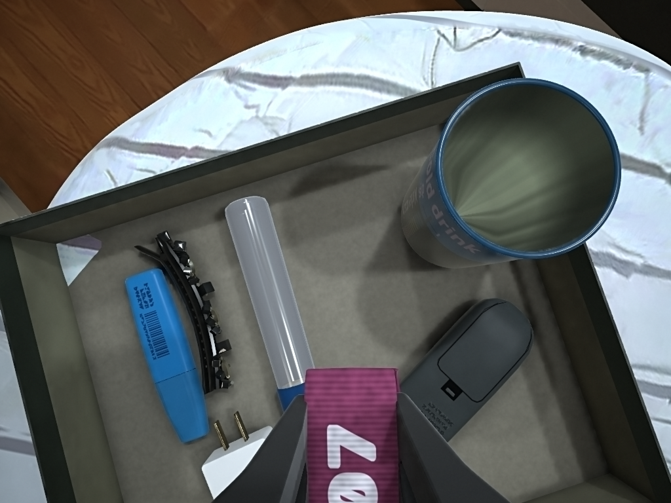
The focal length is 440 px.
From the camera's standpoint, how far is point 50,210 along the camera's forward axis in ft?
0.72

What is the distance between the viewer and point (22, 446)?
26.7cm

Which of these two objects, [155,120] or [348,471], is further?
[155,120]

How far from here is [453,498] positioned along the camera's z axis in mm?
62

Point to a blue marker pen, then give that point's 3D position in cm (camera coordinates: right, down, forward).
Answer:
[165, 338], at (-9.9, 5.1, 25.6)

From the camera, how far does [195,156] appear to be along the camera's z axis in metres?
0.28

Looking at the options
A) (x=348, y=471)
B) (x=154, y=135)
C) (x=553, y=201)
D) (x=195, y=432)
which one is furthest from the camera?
(x=154, y=135)

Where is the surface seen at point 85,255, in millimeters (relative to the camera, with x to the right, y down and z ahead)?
(-157, 3, 275)

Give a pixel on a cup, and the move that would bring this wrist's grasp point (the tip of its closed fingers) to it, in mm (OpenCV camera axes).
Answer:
(541,181), offset (98, -74, 109)

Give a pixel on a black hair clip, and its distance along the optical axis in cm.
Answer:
(212,378), 25.6 cm

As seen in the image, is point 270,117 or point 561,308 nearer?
point 561,308

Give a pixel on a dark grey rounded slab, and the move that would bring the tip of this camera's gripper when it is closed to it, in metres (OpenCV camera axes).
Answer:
(506, 343), offset (0.093, 0.013, 0.141)

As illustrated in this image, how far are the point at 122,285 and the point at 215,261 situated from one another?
6.0 centimetres

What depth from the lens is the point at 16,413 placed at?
269mm

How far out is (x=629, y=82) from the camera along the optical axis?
11.15 inches

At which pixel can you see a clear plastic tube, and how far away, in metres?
[286,353], 0.245 metres

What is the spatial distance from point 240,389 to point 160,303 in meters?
0.07

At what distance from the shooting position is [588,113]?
0.17 m

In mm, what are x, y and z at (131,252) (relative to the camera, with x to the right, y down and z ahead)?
(-128, 1, 275)

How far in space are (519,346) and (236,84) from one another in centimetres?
23.8

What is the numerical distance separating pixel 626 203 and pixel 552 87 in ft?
0.50

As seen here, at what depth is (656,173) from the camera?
277mm
